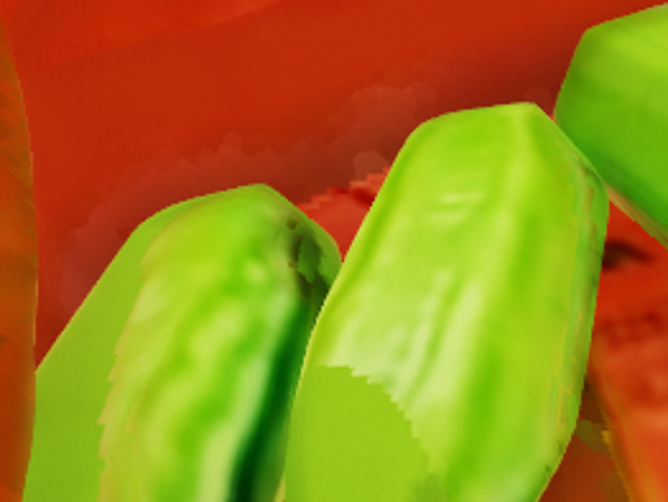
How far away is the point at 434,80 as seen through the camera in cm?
22.7

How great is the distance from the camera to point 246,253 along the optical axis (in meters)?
0.161

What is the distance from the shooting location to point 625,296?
0.597 feet

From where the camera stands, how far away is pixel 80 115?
0.665 ft

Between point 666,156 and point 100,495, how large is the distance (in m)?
0.111

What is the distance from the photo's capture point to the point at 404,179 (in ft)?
0.526

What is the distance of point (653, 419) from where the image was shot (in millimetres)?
152

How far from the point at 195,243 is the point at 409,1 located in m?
0.084

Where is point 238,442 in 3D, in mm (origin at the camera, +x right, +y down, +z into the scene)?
(-14, 29, 134)

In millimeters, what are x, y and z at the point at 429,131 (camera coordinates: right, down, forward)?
(19, -23, 174)

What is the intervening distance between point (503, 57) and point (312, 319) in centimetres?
10.0

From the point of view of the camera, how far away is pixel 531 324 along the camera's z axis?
5.16 inches

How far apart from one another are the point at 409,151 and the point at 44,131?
0.080 meters

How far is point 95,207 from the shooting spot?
22.2cm

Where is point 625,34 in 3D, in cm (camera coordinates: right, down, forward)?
(6.0, -4.4, 17.8)

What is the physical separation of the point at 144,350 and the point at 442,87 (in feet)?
0.396

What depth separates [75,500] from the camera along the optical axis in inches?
4.67
